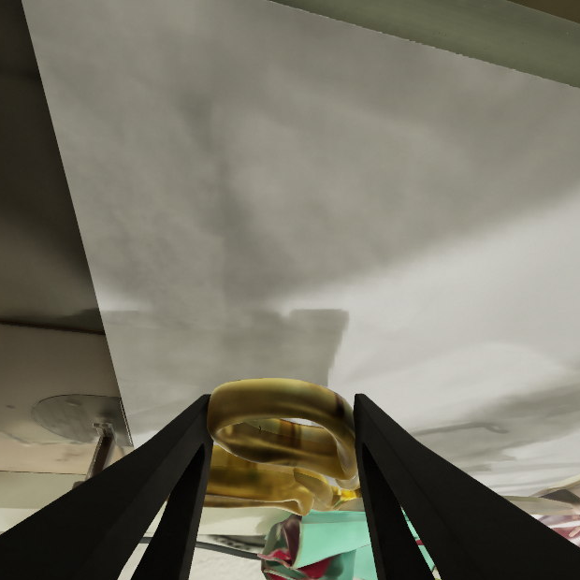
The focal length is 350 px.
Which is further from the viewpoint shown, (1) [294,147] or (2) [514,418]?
(2) [514,418]

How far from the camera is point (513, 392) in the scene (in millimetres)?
171

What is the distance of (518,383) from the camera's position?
165mm

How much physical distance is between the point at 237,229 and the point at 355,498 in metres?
0.138

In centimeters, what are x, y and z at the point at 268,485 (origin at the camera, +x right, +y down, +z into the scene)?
(-0.8, 7.7, 13.6)

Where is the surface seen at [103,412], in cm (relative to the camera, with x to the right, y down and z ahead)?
(-9.8, 6.4, 18.0)

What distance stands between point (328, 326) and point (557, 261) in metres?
0.076

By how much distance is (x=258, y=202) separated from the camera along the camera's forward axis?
0.092m

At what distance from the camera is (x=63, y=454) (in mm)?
222

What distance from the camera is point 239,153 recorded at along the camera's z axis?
83mm

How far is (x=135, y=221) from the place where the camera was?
9.5cm

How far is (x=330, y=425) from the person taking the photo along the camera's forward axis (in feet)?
0.330

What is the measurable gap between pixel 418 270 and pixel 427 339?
41 mm

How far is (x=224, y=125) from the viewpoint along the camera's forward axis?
78 millimetres

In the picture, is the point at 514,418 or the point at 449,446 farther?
the point at 449,446

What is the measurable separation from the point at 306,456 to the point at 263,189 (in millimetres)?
91

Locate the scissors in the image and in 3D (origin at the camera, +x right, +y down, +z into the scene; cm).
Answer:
(258, 476), at (-1.2, 7.4, 13.6)
